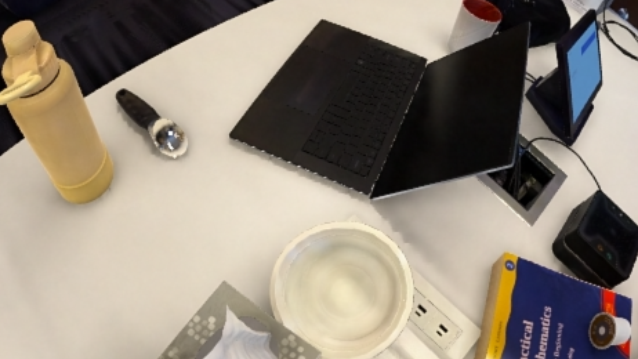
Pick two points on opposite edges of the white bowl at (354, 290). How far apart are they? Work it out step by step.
Real span ≈ 15.4 cm
Edge pixels: (292, 239), (396, 339)
Span in pixels = √((396 - 292)² + (339 - 239)²) = 144 px
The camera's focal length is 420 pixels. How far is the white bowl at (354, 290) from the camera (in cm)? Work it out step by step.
Depth = focal length × real span / span in pixels = 420 × 15.4 / 144 = 44.9 cm
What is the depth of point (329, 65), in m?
0.715
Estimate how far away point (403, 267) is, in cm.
43.3
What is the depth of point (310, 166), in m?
0.595
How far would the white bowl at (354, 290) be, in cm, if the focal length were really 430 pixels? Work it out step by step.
Depth = focal length × real span / span in pixels = 430 × 15.4 / 144 = 46.0 cm
